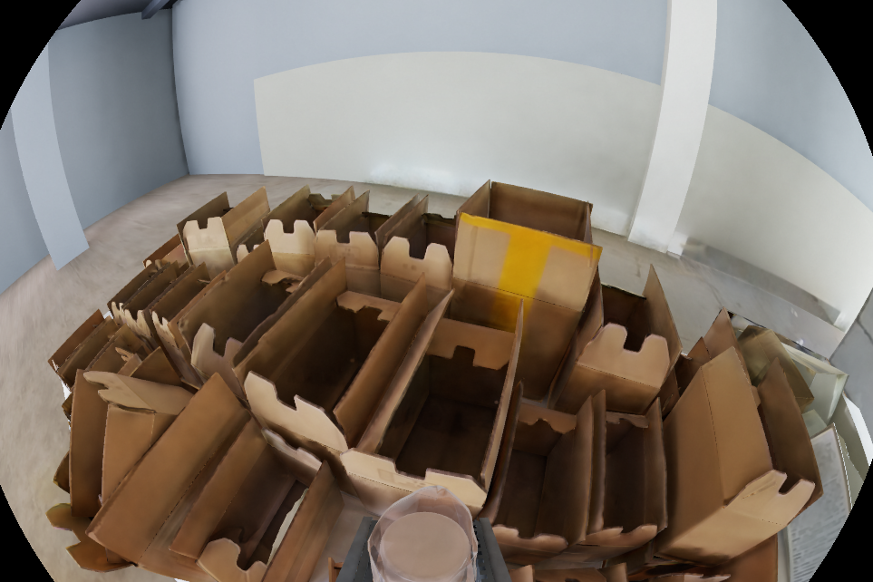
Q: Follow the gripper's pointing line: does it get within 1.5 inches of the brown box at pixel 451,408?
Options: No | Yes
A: No
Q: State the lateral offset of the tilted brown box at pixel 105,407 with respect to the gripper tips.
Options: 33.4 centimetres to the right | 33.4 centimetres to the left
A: 33.4 centimetres to the left
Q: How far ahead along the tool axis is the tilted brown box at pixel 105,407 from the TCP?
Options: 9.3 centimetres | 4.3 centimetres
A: 9.3 centimetres
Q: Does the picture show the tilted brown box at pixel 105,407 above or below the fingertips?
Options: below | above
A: above
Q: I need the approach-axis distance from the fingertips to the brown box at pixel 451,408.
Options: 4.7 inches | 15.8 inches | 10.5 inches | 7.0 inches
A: 15.8 inches
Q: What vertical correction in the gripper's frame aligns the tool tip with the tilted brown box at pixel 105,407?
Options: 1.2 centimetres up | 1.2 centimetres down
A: 1.2 centimetres down
